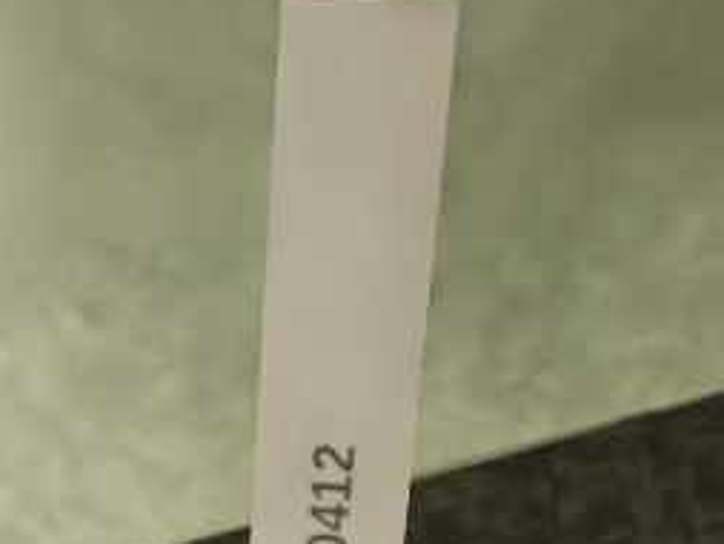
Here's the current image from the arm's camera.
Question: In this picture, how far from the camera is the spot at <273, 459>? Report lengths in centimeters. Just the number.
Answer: 12.8

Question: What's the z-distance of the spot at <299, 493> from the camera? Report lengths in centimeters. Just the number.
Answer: 12.9

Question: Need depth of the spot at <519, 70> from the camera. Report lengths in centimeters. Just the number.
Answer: 11.7

